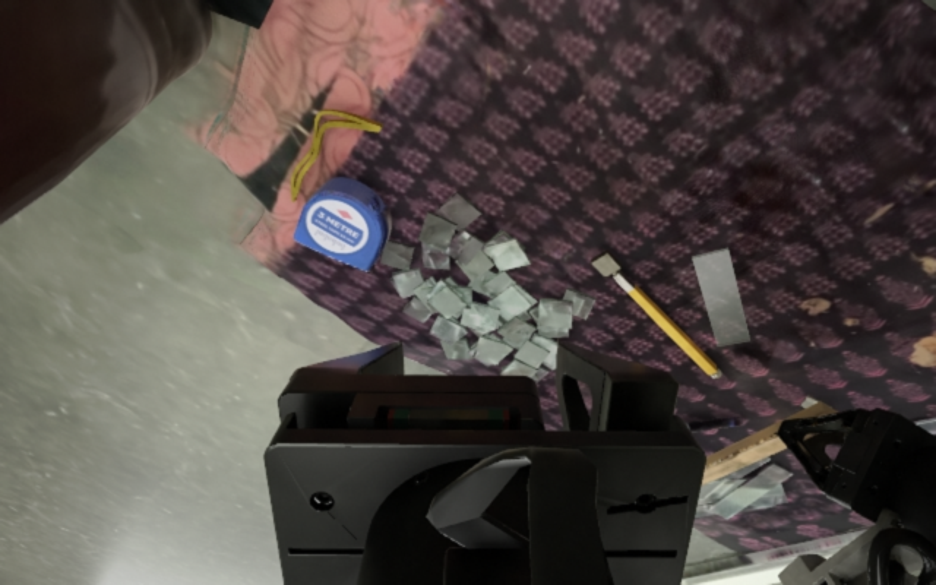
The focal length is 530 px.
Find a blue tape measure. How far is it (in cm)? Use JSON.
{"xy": [361, 221], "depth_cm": 42.3}
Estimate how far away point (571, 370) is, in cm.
19.0
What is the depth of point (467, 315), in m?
0.489
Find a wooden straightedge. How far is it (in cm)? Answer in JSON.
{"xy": [742, 455], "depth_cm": 45.3}
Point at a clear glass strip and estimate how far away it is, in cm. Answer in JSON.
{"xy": [708, 263], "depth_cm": 42.0}
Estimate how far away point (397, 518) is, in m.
0.112
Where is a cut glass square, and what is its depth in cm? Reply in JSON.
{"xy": [442, 237], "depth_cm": 45.0}
